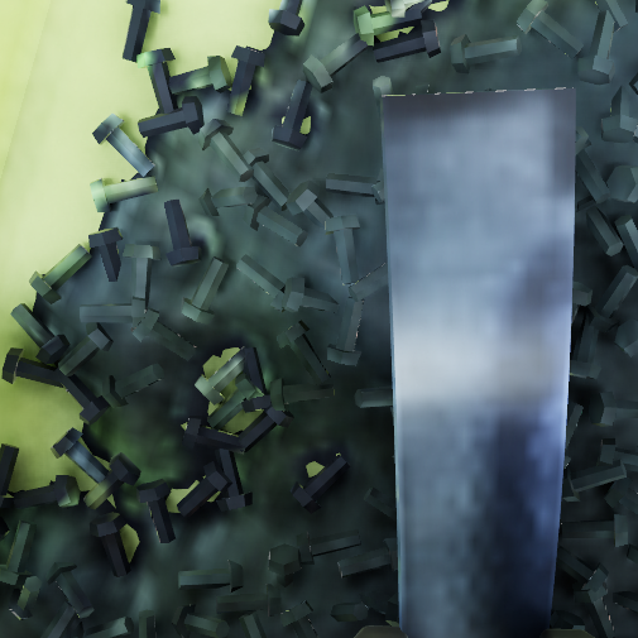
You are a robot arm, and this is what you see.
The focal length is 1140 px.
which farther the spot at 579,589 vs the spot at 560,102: spot at 579,589
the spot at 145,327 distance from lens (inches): 4.8
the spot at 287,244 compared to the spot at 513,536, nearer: spot at 513,536
